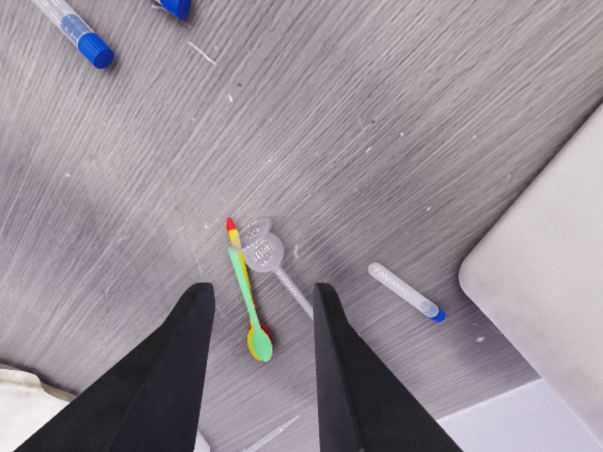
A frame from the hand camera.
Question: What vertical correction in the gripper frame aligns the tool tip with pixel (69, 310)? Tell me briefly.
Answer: Go 3.0in down.

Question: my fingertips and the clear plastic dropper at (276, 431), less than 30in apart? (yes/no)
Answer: yes

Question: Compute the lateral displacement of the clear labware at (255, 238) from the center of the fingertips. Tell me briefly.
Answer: Roughly 0.6in left.

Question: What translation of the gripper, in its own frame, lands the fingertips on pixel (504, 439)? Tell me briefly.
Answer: Approximately 10.7in right, 10.3in down and 3.5in forward.

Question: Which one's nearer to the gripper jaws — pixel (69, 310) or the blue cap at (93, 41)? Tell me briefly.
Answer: My pick is the blue cap at (93, 41).

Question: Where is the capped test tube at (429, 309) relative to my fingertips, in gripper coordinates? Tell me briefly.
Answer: It's 5.2in right, 2.5in down and 3.2in forward.

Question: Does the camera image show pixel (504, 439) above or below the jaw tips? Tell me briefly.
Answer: In the camera image, pixel (504, 439) is below the jaw tips.

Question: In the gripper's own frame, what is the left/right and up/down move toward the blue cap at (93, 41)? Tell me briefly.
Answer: Go 3.5in left and 4.5in up.

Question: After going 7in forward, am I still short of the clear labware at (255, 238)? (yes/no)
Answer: no

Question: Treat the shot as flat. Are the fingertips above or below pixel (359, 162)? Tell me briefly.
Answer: In the shot, the fingertips are below pixel (359, 162).

